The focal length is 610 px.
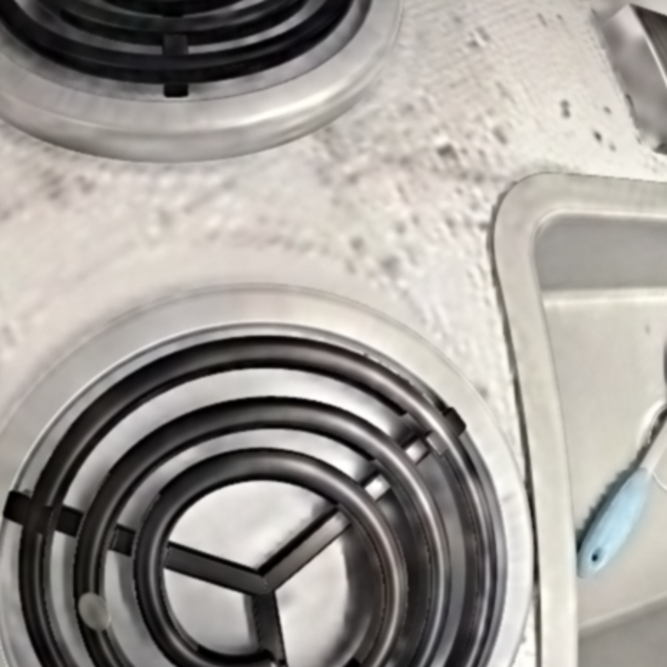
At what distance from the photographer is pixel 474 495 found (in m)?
0.124

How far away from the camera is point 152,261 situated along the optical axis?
0.134 metres

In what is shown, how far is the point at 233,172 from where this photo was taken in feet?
0.473

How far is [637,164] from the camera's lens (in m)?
0.183

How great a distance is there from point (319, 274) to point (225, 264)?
22 mm

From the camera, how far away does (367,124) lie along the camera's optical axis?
15.7cm

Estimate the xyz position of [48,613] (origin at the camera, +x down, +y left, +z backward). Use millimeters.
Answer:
(53, 53, -97)

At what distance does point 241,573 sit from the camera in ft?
0.374

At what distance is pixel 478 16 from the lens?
17.8cm

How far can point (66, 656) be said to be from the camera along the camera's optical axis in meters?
0.097

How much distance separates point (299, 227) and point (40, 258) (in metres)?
0.061

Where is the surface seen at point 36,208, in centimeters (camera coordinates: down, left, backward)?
(-3.2, 6.8, -13.0)

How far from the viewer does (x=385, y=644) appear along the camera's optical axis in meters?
0.111

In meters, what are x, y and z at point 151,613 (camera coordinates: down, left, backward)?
(0.053, 0.033, -0.101)
